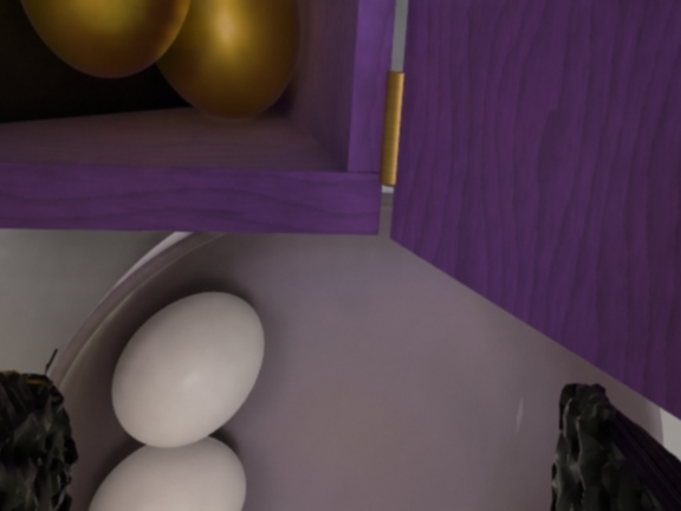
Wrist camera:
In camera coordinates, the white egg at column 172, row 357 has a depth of 32.6 centimeters.
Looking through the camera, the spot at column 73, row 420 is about 34.8 centimeters away.
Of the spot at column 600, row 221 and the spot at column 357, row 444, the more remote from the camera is the spot at column 357, row 444.
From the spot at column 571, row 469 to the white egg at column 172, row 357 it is 24.8 centimeters.
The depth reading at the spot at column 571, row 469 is 9.1 centimeters.
